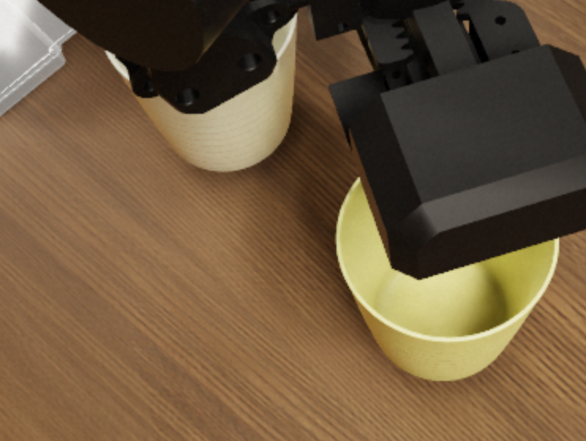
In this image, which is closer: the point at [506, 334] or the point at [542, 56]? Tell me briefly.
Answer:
It looks like the point at [542, 56] is nearer.
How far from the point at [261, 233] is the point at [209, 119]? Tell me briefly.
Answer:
Around 6.9 centimeters, point to point.
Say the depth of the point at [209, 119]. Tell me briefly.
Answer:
45.7 centimeters or so.
